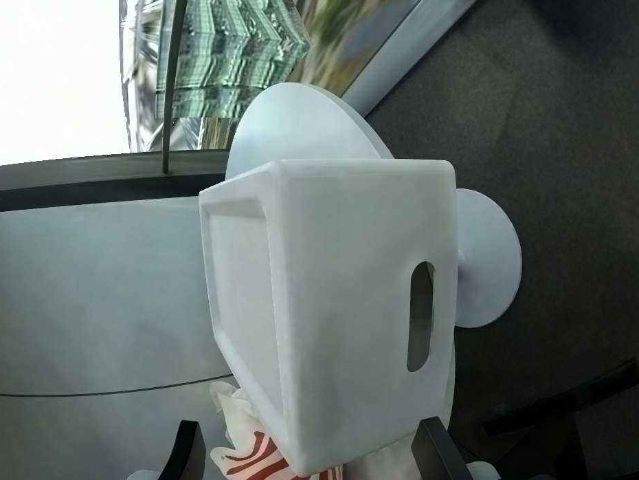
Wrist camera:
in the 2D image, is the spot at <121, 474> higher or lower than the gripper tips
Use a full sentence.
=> In the 2D image, the spot at <121, 474> appears lower than the gripper tips.
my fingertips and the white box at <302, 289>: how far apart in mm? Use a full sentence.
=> From the fingertips, the distance to the white box comes to 88 millimetres.
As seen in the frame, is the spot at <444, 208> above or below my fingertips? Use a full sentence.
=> The spot at <444, 208> appears above the fingertips in the frame.
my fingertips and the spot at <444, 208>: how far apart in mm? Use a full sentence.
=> From the fingertips, the distance to the spot at <444, 208> comes to 196 millimetres.
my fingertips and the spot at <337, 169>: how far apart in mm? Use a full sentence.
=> From the fingertips, the distance to the spot at <337, 169> comes to 146 millimetres.
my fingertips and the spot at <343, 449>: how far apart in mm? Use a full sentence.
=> From the fingertips, the distance to the spot at <343, 449> comes to 153 millimetres.
